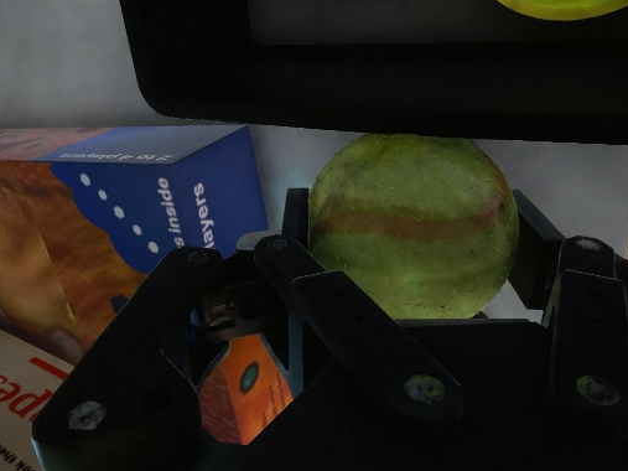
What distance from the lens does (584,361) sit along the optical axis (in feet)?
0.263

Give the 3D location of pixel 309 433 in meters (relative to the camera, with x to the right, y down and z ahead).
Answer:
(-0.001, 0.030, 0.076)

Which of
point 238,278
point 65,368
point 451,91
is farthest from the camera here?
point 65,368

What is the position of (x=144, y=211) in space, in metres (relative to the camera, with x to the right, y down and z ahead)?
(-0.064, -0.009, 0.192)

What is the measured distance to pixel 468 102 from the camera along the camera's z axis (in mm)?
133

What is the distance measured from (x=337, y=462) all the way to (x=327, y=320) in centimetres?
2.6

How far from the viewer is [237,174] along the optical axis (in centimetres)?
21.2

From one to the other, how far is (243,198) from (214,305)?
106 millimetres

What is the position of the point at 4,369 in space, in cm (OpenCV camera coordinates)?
(-14.5, 6.3, 23.9)

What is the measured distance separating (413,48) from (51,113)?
19.8 cm

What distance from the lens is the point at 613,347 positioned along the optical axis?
83 millimetres

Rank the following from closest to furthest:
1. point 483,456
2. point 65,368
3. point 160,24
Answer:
point 483,456, point 160,24, point 65,368

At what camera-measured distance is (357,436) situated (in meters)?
0.074

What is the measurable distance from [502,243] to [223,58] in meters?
0.123

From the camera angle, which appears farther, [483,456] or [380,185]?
[380,185]

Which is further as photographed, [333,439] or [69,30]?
[69,30]

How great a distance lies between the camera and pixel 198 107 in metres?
0.165

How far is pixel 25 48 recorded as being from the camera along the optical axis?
0.847 feet

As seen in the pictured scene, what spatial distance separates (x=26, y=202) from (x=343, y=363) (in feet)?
0.633

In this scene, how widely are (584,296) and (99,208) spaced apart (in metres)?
0.175

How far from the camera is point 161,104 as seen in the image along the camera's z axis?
6.72 inches

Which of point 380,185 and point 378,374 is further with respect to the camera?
point 380,185

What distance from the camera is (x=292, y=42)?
0.192 meters
